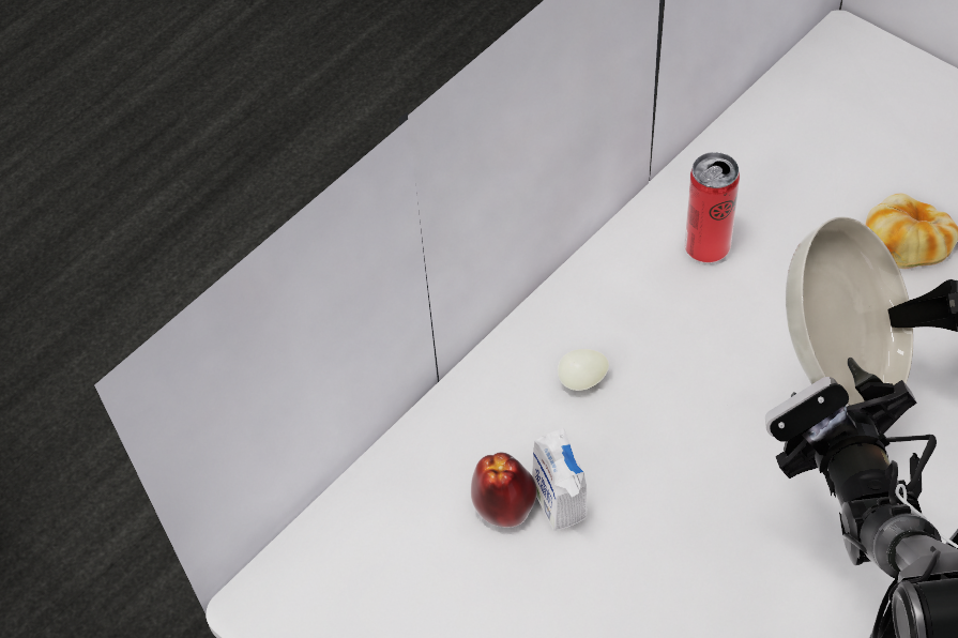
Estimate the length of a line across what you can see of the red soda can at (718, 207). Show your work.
True span ≈ 5.5 cm
Opposite edges: (688, 205), (735, 209)
Apparent span = sqrt((735 - 688)^2 + (209 - 205)^2) = 47 px
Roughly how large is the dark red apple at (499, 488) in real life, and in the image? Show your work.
True span ≈ 7.6 cm
Opposite edges: (472, 475), (533, 505)
Apparent span = sqrt((533 - 472)^2 + (505 - 475)^2) = 68 px
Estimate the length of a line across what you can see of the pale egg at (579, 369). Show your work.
True span ≈ 5.9 cm
Opposite edges: (557, 369), (607, 369)
Apparent span = 607 - 557 = 50 px
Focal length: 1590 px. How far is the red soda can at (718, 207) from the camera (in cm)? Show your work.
Distance = focal length * true span / apparent span = 1590 * 5.5 / 47 = 186.1 cm
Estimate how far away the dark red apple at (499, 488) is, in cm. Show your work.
Distance = focal length * true span / apparent span = 1590 * 7.6 / 68 = 177.7 cm
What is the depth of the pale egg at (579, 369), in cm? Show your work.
Distance = focal length * true span / apparent span = 1590 * 5.9 / 50 = 187.6 cm
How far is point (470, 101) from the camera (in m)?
1.600
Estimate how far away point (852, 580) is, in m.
1.717
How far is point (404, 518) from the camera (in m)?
1.807
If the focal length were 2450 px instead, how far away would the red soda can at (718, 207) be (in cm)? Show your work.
Distance = focal length * true span / apparent span = 2450 * 5.5 / 47 = 286.7 cm
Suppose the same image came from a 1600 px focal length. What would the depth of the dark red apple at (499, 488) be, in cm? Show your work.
Distance = focal length * true span / apparent span = 1600 * 7.6 / 68 = 178.8 cm
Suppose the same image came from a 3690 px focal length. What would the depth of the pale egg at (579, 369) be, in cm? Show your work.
Distance = focal length * true span / apparent span = 3690 * 5.9 / 50 = 435.4 cm
